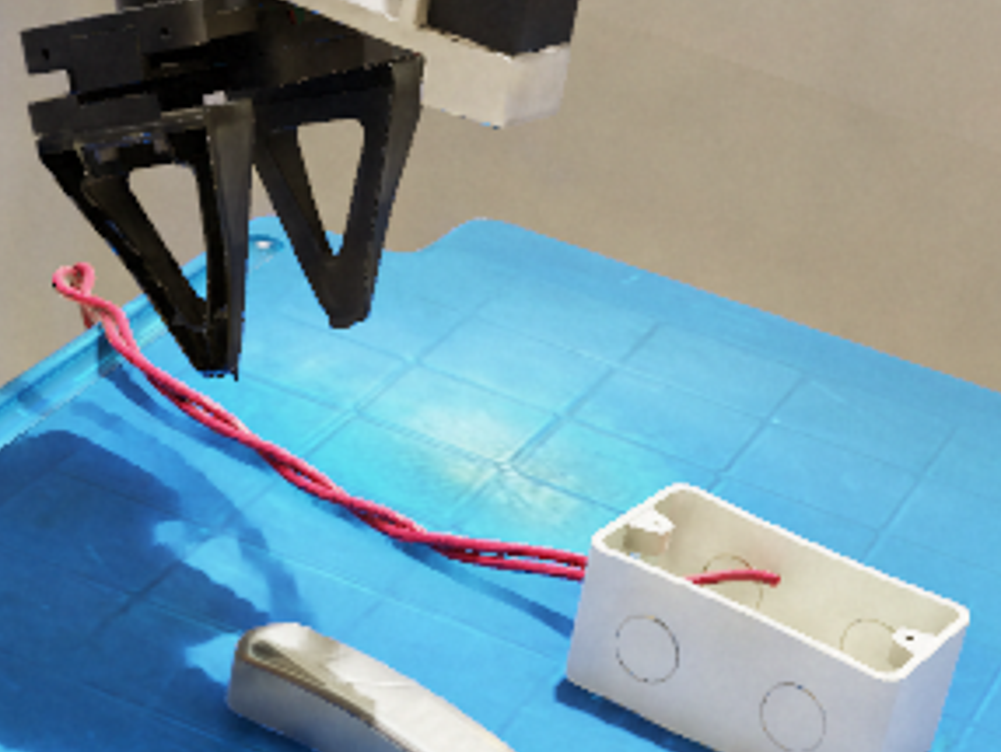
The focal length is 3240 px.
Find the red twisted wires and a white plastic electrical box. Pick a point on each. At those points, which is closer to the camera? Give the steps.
Red twisted wires: at (355, 508), depth ≈ 101.1 cm
White plastic electrical box: at (778, 694), depth ≈ 91.2 cm
Comparison: 91.2 < 101.1
Closer: white plastic electrical box
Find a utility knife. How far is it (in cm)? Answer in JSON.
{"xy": [323, 708], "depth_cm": 87.8}
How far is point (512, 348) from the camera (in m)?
1.158
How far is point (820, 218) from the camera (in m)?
1.444
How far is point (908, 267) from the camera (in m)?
1.436
